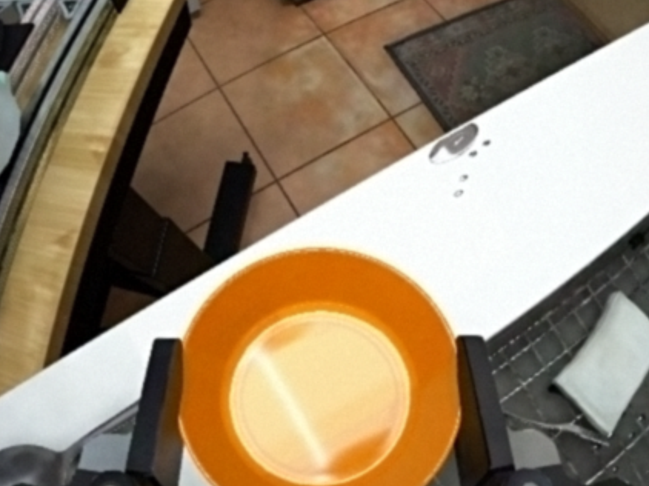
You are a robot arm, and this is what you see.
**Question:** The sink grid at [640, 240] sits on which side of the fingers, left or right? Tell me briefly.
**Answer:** right

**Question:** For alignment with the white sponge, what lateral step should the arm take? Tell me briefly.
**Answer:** 26.7 cm to the right.

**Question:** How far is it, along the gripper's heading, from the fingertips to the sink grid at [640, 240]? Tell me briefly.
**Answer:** Something like 22.3 cm.

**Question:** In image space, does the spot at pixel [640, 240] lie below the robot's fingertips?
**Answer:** No.

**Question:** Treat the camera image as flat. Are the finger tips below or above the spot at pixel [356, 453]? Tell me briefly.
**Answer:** The finger tips appear above the spot at pixel [356, 453] in the camera image.

